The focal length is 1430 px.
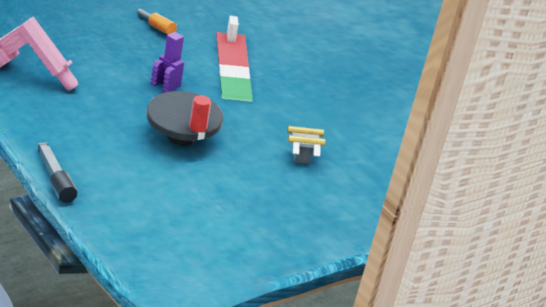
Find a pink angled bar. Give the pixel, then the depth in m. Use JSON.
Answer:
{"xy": [46, 49], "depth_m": 1.597}

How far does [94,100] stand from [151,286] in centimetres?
32.0

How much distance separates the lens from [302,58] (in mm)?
1763

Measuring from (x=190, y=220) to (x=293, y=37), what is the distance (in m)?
0.42

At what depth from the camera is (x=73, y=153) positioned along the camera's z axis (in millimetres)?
1524

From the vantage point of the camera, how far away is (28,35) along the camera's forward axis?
5.228 ft

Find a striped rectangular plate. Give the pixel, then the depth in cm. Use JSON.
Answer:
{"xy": [227, 57], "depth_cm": 172.9}

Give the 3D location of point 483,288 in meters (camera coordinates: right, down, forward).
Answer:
(0.207, 0.133, 1.407)

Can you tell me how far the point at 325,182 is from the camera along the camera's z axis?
5.103 feet

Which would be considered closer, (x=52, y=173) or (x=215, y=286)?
(x=215, y=286)

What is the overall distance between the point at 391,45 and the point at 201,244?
0.51 m

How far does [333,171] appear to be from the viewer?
1.57m

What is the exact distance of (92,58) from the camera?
1.69m

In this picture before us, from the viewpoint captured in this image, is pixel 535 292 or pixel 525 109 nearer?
pixel 525 109

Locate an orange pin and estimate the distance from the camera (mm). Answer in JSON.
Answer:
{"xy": [155, 23], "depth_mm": 1753}

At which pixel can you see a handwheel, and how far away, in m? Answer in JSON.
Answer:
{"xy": [183, 119], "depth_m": 1.547}

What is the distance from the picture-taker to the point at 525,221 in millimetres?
1377

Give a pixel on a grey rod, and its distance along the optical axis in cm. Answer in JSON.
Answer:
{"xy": [59, 185], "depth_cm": 144.4}

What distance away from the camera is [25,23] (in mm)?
1590

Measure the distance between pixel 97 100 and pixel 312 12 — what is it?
37.4cm

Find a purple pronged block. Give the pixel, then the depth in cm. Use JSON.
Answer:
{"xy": [172, 80], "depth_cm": 164.5}

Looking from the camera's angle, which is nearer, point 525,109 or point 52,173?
point 525,109

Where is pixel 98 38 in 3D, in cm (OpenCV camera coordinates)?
(-21.1, -13.9, 172.4)
